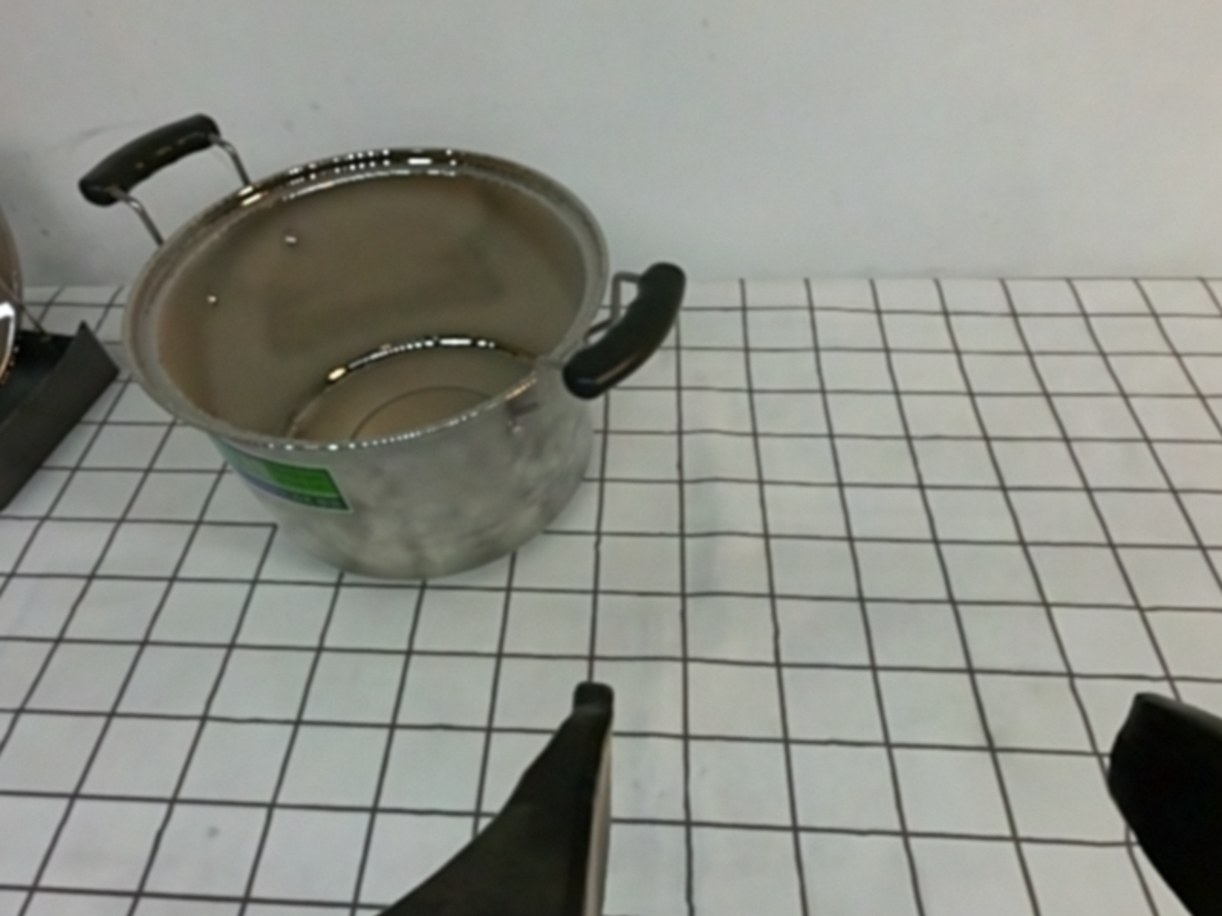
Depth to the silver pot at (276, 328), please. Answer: The depth is 41.8 cm.
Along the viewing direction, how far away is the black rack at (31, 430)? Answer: Around 42.5 cm.
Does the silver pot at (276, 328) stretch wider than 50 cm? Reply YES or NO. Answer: NO
